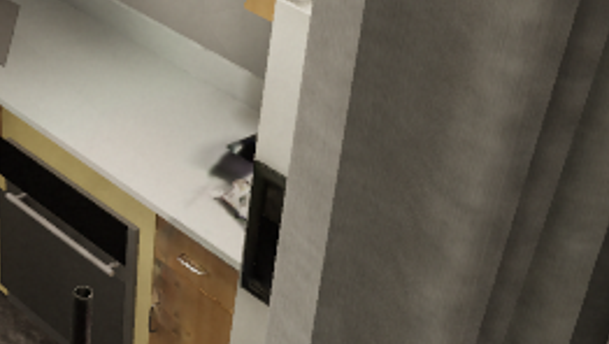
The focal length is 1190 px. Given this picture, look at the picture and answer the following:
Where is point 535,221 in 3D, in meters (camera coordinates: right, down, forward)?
(0.143, 0.032, 0.764)

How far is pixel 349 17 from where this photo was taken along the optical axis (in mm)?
648

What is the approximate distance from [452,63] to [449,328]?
16.9 centimetres

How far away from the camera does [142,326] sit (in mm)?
3550

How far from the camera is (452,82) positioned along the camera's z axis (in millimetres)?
714

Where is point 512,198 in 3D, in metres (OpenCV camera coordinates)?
(0.121, 0.016, 0.717)

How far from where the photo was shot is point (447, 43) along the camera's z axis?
28.42 inches

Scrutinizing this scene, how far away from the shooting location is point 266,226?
2.762 m

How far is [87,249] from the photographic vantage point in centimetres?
360.3

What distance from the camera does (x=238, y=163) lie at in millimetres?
3537

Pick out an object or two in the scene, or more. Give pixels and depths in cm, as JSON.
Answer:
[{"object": "kitchen drawer", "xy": [210, 263], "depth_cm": 321.1}, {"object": "grey curtain", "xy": [459, 249], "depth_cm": 73.3}]

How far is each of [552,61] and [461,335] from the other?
193 mm

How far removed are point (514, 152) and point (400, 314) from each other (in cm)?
15.2

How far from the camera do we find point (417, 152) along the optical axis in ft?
2.511
